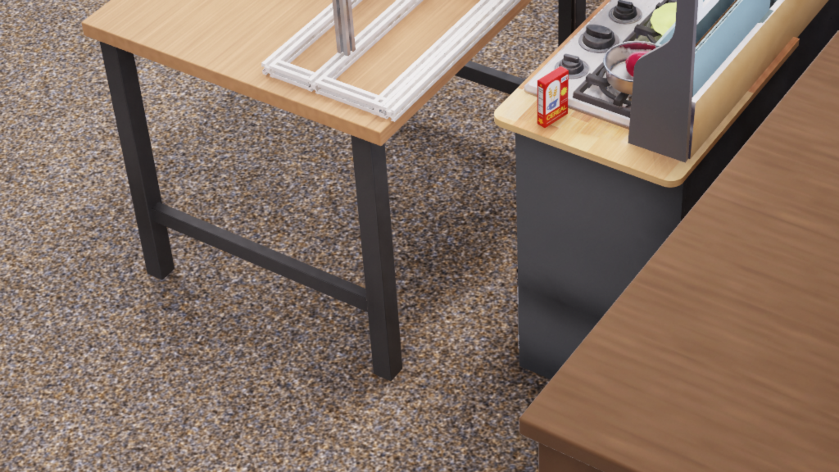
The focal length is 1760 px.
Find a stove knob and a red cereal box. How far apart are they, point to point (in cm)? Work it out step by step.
Stove knob: at (594, 41), depth: about 254.9 cm
Red cereal box: at (546, 89), depth: about 239.9 cm
Offset across the image: about 11.5 cm
Depth offset = 254.9 - 239.9 = 15.0 cm
Distance = sqrt(offset across the image^2 + depth offset^2) = sqrt(11.5^2 + 15.0^2) = 18.9 cm
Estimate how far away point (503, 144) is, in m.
3.269
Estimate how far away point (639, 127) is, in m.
2.379
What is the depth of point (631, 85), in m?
2.418
